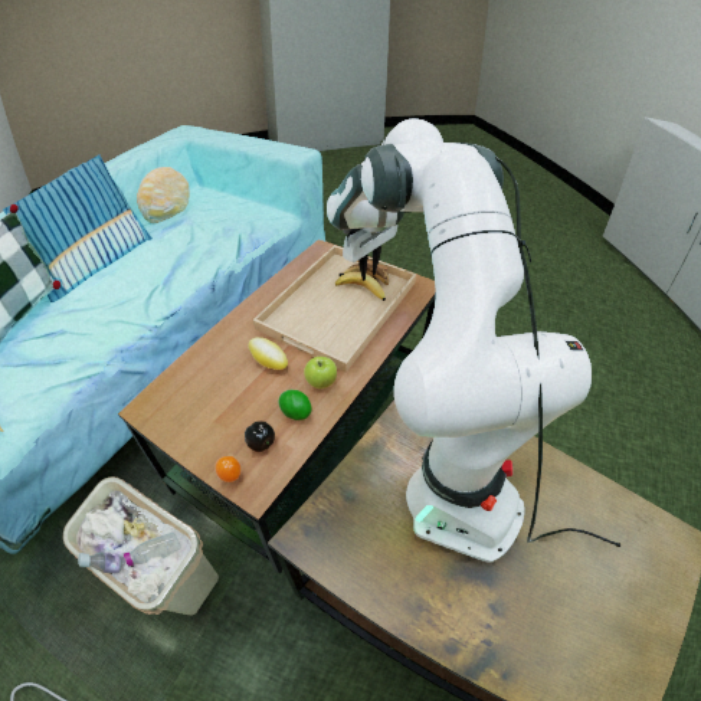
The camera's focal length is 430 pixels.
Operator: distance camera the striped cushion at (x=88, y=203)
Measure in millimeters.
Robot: 1311 mm.
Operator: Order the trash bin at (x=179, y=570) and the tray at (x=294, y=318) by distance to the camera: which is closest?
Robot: The trash bin.
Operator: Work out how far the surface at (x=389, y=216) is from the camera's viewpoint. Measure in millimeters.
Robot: 958 mm.
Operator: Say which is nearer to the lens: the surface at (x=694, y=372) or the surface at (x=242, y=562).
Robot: The surface at (x=242, y=562).
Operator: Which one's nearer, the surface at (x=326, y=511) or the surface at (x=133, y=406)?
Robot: The surface at (x=326, y=511).
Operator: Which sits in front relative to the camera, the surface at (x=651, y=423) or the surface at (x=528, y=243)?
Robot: The surface at (x=651, y=423).
